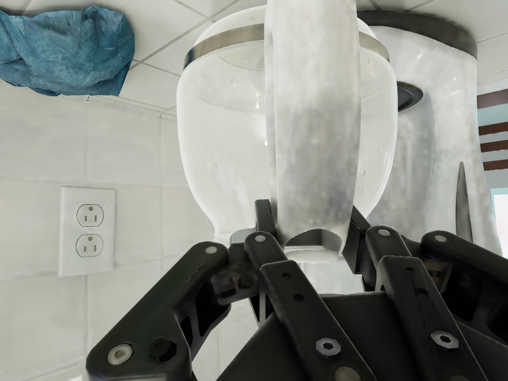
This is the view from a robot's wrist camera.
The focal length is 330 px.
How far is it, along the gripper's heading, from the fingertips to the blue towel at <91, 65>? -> About 15.5cm
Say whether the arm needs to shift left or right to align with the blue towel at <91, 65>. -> Left
